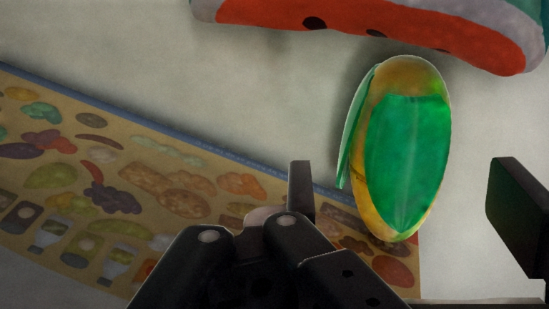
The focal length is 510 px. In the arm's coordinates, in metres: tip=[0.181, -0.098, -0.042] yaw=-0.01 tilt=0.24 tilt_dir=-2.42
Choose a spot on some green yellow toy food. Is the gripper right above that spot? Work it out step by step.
Green yellow toy food: pixel (406, 110)
Spot straight below the gripper: (396, 148)
Error right in the picture: about 0.002 m
Error up in the picture: about 0.013 m
Picture right, in the arm's axes = (cos(yaw), sin(yaw)) = (cos(-0.01), sin(-0.01)) = (1.000, -0.010)
Picture up, in the arm's axes = (-sin(yaw), cos(yaw)) = (0.010, 1.000)
Move = error right * picture right + error up * picture up = 0.002 * (1.000, -0.010) + 0.013 * (0.010, 1.000) = (0.002, 0.013) m
New position = tip + move = (0.181, -0.098) + (0.002, 0.013) = (0.183, -0.085) m
Distance to move = sqrt(0.002^2 + 0.013^2) = 0.013 m
Lined up (within 0.02 m)? 0.013 < 0.02, so yes
